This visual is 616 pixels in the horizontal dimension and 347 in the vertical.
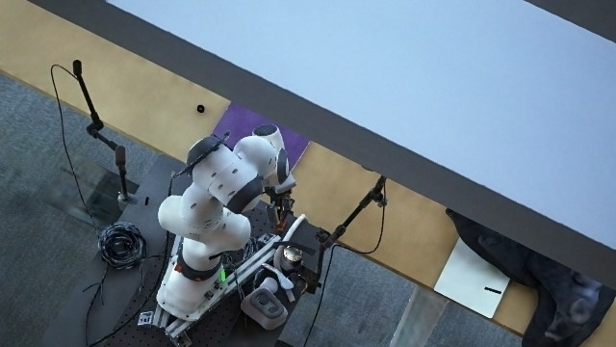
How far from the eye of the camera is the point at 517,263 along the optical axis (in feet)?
13.595

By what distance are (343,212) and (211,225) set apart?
0.906m

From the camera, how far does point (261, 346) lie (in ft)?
12.718

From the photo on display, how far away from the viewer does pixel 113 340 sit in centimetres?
382.3

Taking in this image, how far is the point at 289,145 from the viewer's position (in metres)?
4.310

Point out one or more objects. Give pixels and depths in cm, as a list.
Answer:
- aluminium bar (269, 256): 395.4 cm
- white board (464, 265): 417.4 cm
- headset (261, 310): 383.7 cm
- grey cable coil (229, 265): 393.7 cm
- dark cable coil (131, 258): 393.5 cm

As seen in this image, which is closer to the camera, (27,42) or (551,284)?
(551,284)

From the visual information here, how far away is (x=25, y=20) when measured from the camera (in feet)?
14.586

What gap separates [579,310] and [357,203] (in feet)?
2.548

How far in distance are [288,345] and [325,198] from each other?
0.740m

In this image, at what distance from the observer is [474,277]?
4159 mm

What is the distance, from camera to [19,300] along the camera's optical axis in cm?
474.7

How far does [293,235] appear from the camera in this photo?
405.4 cm

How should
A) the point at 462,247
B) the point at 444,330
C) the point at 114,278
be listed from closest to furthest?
the point at 114,278, the point at 462,247, the point at 444,330

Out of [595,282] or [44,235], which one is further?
[44,235]

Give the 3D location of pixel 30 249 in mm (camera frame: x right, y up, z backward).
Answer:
(-1021, -278, -4847)

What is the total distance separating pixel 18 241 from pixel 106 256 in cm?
104.7

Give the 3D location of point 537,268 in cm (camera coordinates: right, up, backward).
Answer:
(71.7, -29.6, -411.8)
